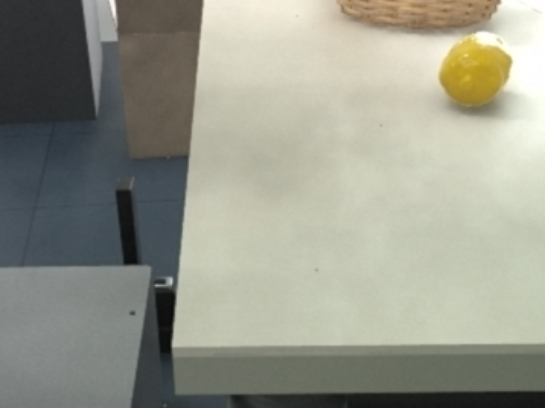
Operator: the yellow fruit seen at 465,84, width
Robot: 62 millimeters
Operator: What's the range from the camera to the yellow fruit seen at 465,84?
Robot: 503 millimeters
